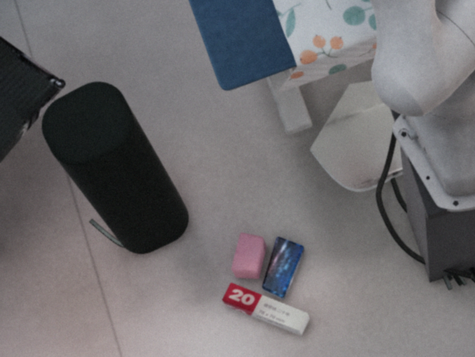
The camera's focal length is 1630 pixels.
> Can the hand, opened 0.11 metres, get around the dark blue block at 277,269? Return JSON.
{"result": true}
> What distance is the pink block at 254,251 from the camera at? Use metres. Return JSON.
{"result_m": 3.14}
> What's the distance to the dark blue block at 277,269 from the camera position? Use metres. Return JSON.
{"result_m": 3.17}
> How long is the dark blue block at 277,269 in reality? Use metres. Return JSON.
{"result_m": 0.11}
